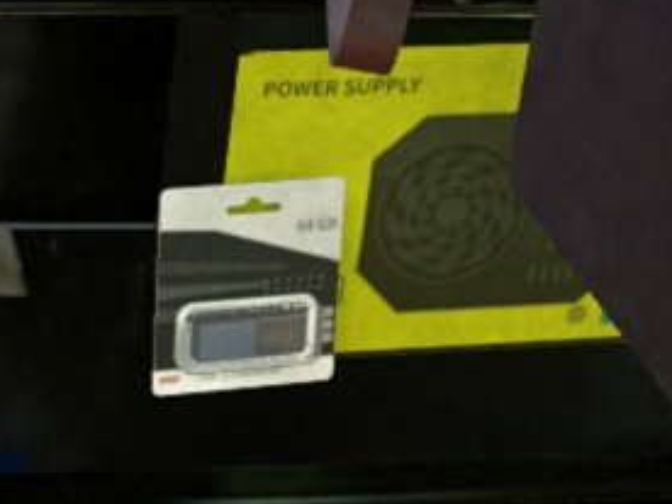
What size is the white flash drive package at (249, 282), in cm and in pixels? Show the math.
Physical size ≈ 11.0 cm
Opposite edges: (249, 183), (249, 387)
Apparent size = 387 − 183 = 204 px
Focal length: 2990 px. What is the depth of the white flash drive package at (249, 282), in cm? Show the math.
Depth = focal length × physical size ÷ apparent size = 2990 × 11.0 ÷ 204 = 161.2 cm
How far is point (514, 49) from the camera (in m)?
1.506
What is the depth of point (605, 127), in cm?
87.8
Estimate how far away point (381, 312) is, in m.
1.571
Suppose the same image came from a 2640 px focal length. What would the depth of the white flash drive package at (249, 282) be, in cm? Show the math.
Depth = focal length × physical size ÷ apparent size = 2640 × 11.0 ÷ 204 = 142.4 cm
